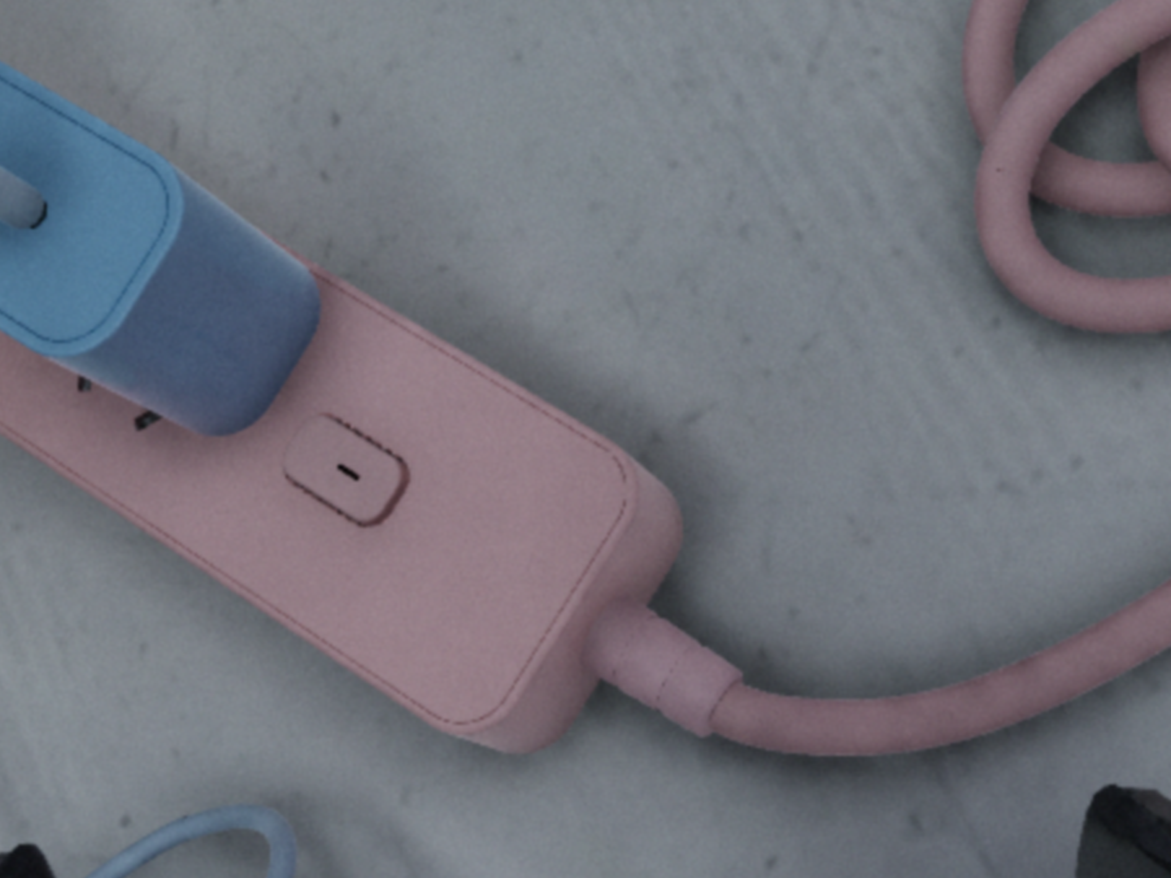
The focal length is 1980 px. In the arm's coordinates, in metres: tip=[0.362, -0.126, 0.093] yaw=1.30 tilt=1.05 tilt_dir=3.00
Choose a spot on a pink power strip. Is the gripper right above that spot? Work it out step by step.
Pink power strip: at (502, 518)
Where the gripper would land: (832, 862)
Error right in the image: about -0.036 m
Error up in the image: about 0.046 m
Image right, in the arm's axes = (cos(yaw), sin(yaw)) = (cos(1.30), sin(1.30)) = (0.267, 0.964)
Image up, in the arm's axes = (-sin(yaw), cos(yaw)) = (-0.964, 0.267)
Move = error right * image right + error up * image up = -0.036 * (0.267, 0.964) + 0.046 * (-0.964, 0.267) = (-0.054, -0.022) m
Target = tip + move = (0.362, -0.126) + (-0.054, -0.022) = (0.308, -0.148) m
Distance to move = sqrt((-0.054)^2 + (-0.022)^2) = 0.058 m
Lined up (within 0.02 m)? 0.058 >= 0.02, so no
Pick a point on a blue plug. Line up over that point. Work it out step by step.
Blue plug: at (157, 300)
Where the gripper would land: (832, 862)
Error right in the image: about -0.066 m
Error up in the image: about 0.069 m
Image right, in the arm's axes = (cos(yaw), sin(yaw)) = (cos(1.30), sin(1.30)) = (0.267, 0.964)
Image up, in the arm's axes = (-sin(yaw), cos(yaw)) = (-0.964, 0.267)
Move = error right * image right + error up * image up = -0.066 * (0.267, 0.964) + 0.069 * (-0.964, 0.267) = (-0.084, -0.045) m
Target = tip + move = (0.362, -0.126) + (-0.084, -0.045) = (0.278, -0.171) m
Distance to move = sqrt((-0.084)^2 + (-0.045)^2) = 0.095 m
Already lined up (within 0.02 m)? 0.095 >= 0.02, so no
